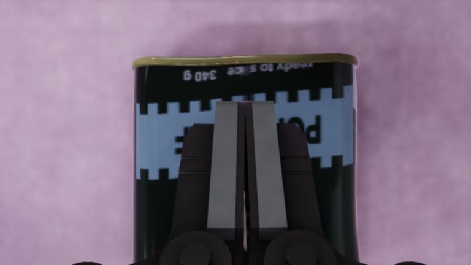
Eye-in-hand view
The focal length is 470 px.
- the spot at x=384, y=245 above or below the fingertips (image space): Below.
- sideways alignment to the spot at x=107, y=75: Left by 64 millimetres.
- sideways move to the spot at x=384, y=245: Right by 69 millimetres.
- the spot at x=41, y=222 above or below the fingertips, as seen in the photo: Below.
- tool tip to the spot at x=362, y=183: 128 millimetres.
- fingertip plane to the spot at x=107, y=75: 103 millimetres.
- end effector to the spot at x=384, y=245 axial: 45 millimetres.
